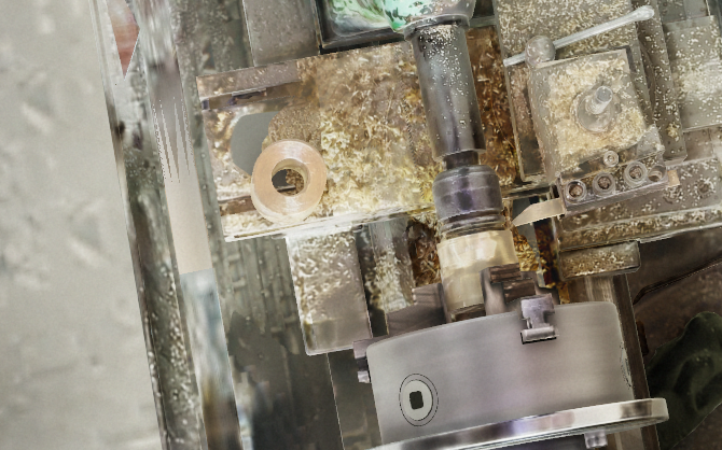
**Question:** If I'm looking through this camera, how far away is the bushing at (273,209)? Report lengths in m. Just the number.
**Answer:** 1.68

**Question:** How far does the camera sit from the brass workpiece at (495,250)? Report lengths in m. Just the number.
**Answer:** 1.62

**Question:** Please verify whether the lens is less than 1.1 m from the surface at (495,245).
**Answer:** no

**Question:** does the camera sit more than 0.8 m from the surface at (345,94)
**Answer:** yes

**Question:** What depth would a depth sensor at the camera report for the surface at (605,310)? Report lengths in m. Just the number.
**Answer:** 1.60

**Question:** What's the depth of the surface at (527,176) in this frame? Report lengths in m. Just the number.
**Answer:** 1.67

**Question:** Give the 3D distance separating the brass workpiece at (495,250) and the bushing at (273,209). Report lengths in m. Just the number.
**Answer:** 0.16

